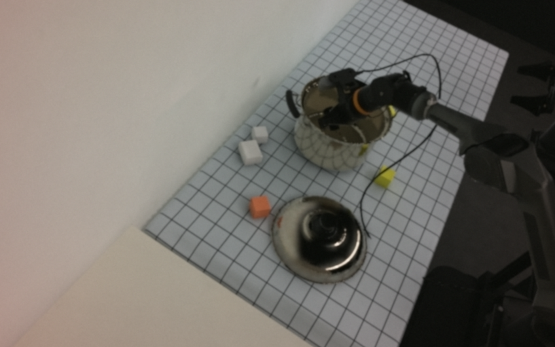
The depth at the silver pot lid located at (320, 222) is 915 mm.
The depth of the white block located at (255, 157) is 1017 mm.
Seen from the camera, point (451, 175) lies at a depth of 1143 mm.
Of point (391, 205) and point (338, 314), the one sitting further away is point (391, 205).
The real-world distance between the white block located at (255, 157) and the silver pot lid located at (320, 222) is approximately 219 mm.
From where the picture was taken, point (260, 133) is about 1059 mm away.
The distance between the lens and point (234, 207) is 957 mm.
Point (384, 195) and point (338, 314) are 324 mm apart.
